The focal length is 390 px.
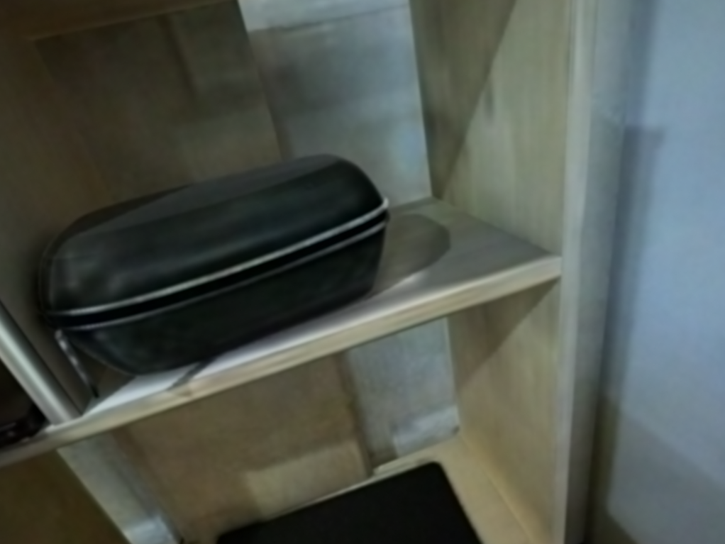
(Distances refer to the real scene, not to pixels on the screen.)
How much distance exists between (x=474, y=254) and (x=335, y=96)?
0.286 m

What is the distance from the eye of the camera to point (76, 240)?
0.245m

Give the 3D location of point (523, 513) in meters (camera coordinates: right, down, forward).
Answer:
(0.228, 0.345, 0.562)

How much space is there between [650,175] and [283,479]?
2.491ft

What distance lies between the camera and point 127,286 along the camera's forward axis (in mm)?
241

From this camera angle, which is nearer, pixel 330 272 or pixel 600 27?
pixel 330 272

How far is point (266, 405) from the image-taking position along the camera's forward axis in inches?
22.66

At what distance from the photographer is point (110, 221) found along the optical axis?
265 mm

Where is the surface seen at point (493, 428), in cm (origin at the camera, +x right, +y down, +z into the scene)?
(18.9, 22.8, 57.7)

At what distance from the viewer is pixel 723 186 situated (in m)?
0.542

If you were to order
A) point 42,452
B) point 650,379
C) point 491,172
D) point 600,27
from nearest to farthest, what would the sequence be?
point 42,452, point 491,172, point 600,27, point 650,379

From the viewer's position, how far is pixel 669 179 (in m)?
0.607

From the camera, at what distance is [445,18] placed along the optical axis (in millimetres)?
386

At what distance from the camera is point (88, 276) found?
23.8 centimetres

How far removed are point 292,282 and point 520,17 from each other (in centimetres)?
25.3

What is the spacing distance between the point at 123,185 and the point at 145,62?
0.129 metres

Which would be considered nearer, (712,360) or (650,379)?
(712,360)

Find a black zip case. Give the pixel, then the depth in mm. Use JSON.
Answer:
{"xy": [213, 260], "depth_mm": 251}
